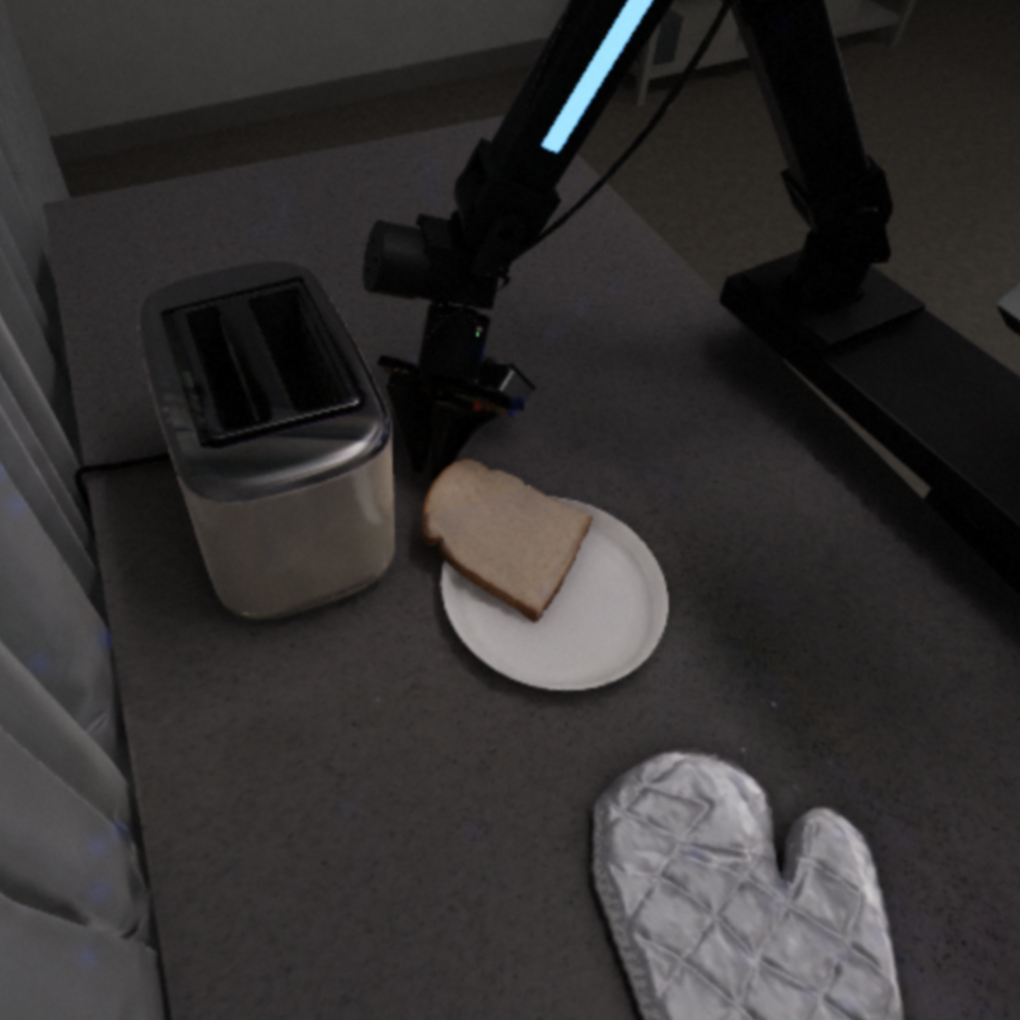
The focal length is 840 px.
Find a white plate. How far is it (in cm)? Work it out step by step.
Location: (600, 587)
Edges: (472, 653), (650, 554)
Size in the image = √((650 − 472)² + (653 − 554)²) = 204 px
Physical size ≈ 18.1 cm
Distance = focal length × physical size ÷ size in the image = 840 × 18.1 ÷ 204 = 74.5 cm
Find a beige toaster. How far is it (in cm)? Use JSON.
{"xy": [296, 430], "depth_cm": 59.7}
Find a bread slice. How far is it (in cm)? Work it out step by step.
Location: (501, 548)
Edges: (425, 498), (568, 572)
Size in the image = √((568 − 425)² + (572 − 498)²) = 161 px
Physical size ≈ 13.8 cm
Distance = focal length × physical size ÷ size in the image = 840 × 13.8 ÷ 161 = 72.0 cm
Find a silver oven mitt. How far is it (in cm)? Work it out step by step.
Location: (736, 919)
Edges: (612, 937), (883, 893)
Size in the image = √((883 − 612)² + (937 − 893)²) = 275 px
Physical size ≈ 18.1 cm
Distance = focal length × physical size ÷ size in the image = 840 × 18.1 ÷ 275 = 55.3 cm
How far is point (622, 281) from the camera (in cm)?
101.0
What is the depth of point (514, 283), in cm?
100.7
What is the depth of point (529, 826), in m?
0.59
